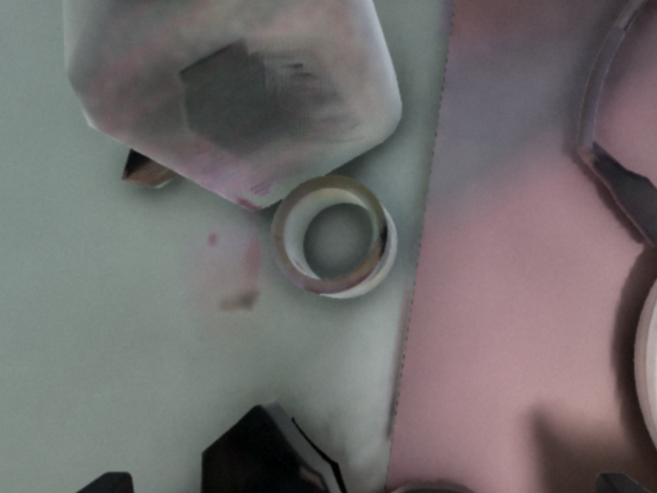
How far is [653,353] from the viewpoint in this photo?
116 mm

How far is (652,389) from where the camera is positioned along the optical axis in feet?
0.377

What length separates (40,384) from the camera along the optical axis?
19.1 centimetres

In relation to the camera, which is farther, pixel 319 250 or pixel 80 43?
pixel 319 250

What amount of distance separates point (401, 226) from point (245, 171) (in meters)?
0.051

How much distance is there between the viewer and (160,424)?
17.7 centimetres

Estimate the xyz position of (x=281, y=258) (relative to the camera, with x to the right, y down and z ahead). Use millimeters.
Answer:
(-13, 3, 154)

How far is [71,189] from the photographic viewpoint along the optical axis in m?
0.201

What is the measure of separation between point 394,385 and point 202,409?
2.44 inches

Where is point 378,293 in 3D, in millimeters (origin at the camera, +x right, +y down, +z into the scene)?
(16, 14, 164)

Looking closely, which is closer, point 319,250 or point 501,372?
point 501,372

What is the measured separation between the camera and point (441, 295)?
15.4 centimetres

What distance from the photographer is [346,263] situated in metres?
0.167

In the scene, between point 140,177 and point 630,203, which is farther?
point 140,177

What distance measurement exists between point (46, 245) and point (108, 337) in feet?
0.143

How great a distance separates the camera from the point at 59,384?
189mm
